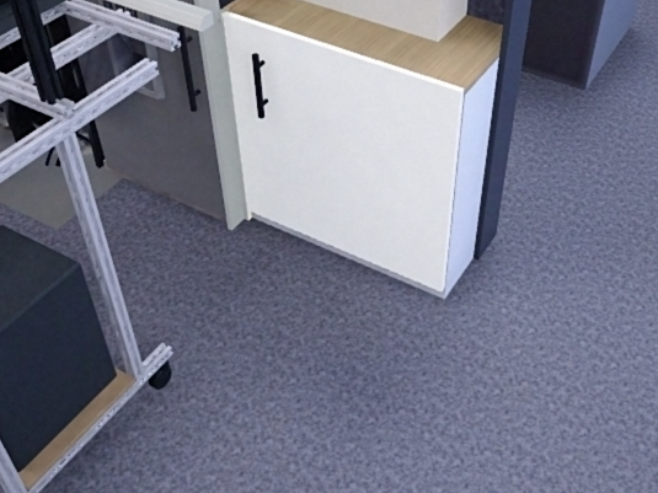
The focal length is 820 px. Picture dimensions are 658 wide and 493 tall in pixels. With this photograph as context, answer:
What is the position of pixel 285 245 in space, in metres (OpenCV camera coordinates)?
(-0.086, -0.003, 1.709)

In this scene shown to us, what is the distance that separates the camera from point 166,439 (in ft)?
4.561

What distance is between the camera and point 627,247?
167.4 centimetres

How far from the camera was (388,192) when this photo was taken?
57.98 inches

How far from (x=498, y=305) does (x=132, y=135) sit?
0.823m

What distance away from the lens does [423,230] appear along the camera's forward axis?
1482 millimetres

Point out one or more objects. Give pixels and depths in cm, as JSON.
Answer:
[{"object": "cupboard door", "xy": [375, 146], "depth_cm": 141.9}]

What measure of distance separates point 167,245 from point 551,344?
0.792 meters

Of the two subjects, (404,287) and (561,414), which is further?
(404,287)

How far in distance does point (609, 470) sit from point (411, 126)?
25.44 inches

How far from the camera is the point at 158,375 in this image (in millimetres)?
1435

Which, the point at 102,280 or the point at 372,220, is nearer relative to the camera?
the point at 102,280

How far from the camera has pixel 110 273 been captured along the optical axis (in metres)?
1.224

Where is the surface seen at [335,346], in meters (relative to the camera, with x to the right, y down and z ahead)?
(0.013, 0.182, 1.516)

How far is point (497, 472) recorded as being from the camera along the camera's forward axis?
1.319 metres

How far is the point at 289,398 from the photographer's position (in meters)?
1.437

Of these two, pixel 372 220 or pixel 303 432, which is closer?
pixel 303 432

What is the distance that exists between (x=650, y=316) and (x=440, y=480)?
54.5 centimetres
